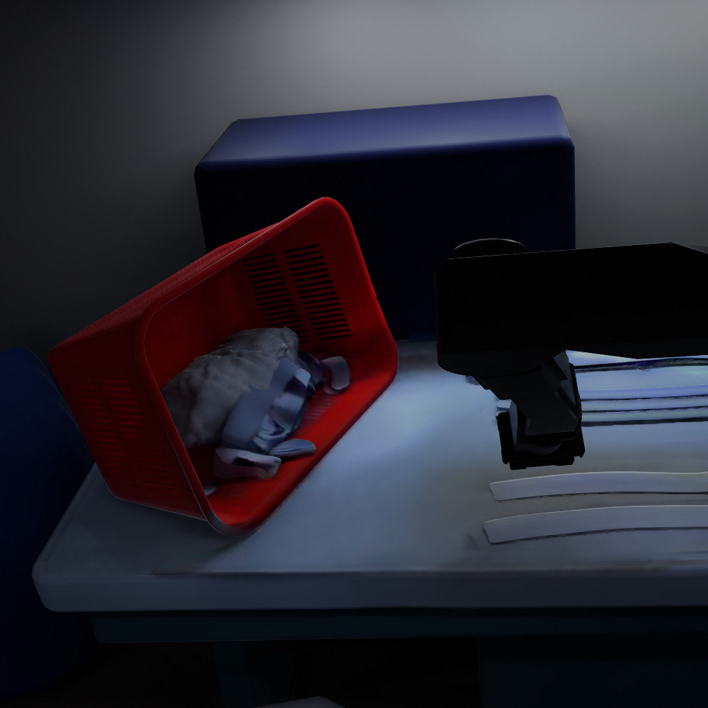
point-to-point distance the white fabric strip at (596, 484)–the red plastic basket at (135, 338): 0.66m.
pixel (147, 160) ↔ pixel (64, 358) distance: 0.96m.
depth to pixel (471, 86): 2.22m.
